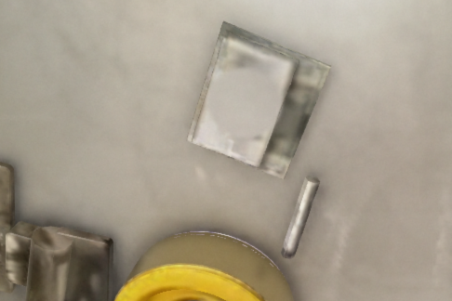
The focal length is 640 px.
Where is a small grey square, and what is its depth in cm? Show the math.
Location: (245, 85)
Edge pixels: (230, 158), (277, 43)
Apparent size = sqrt((277 - 230)**2 + (158 - 43)**2) = 124 px
Actual size ~ 2.8 cm
Depth = focal length * actual size / apparent size = 640 * 2.8 / 124 = 14.5 cm
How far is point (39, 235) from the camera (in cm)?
16.1
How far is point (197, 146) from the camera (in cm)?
15.0
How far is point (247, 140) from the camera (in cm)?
14.5
